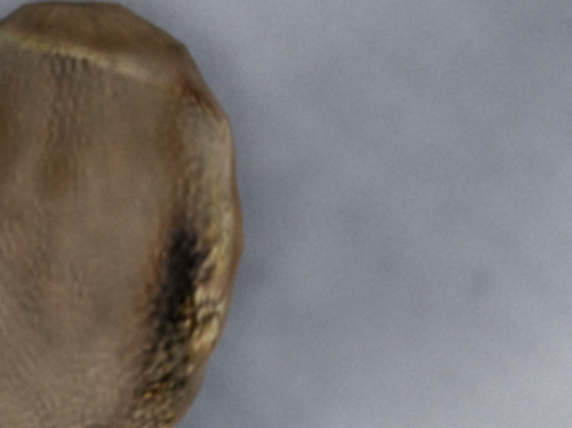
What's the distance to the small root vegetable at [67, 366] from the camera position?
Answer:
14.9 cm.
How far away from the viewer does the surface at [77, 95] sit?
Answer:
14.6 cm.
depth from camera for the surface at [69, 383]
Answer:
15.1 cm.
